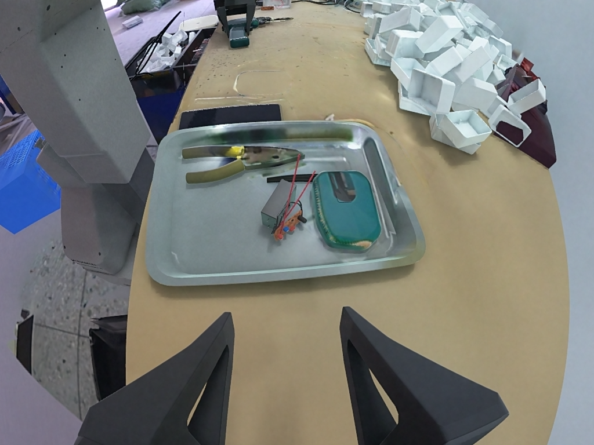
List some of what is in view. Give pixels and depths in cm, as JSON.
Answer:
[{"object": "teal rounded block", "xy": [352, 219], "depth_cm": 26.9}, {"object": "loose white enclosure", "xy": [461, 128], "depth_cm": 35.2}]

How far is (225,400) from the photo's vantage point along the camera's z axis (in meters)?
0.082

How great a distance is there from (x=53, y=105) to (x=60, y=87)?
0.050 metres

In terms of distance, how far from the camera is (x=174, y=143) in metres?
0.311

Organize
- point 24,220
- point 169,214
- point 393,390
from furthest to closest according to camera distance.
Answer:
point 24,220 > point 169,214 > point 393,390

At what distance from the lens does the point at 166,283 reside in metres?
0.222

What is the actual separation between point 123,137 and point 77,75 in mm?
198

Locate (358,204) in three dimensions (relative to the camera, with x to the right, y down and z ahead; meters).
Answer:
(0.067, -0.019, 0.276)

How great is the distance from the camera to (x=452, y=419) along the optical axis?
3.3 cm

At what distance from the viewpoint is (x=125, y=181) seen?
0.506m

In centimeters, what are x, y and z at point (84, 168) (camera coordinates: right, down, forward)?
(-49.9, -12.8, 45.5)

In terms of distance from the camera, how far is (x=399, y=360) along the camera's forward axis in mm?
59

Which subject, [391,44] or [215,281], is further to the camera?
[391,44]

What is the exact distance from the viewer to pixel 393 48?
1.251ft

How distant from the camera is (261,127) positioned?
32.5 cm

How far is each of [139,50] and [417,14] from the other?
1376mm

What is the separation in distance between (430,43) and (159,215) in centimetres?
49.9

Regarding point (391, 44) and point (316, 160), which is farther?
point (391, 44)
